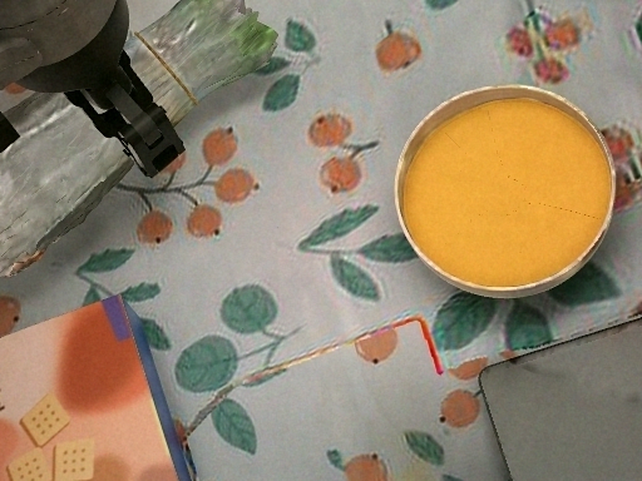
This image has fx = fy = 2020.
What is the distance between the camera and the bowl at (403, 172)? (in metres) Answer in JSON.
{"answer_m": 1.099}

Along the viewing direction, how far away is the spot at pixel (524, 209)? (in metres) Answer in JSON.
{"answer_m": 1.091}

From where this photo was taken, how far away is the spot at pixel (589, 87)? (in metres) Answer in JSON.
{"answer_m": 1.153}

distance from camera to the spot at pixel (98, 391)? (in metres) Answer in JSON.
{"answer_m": 1.089}

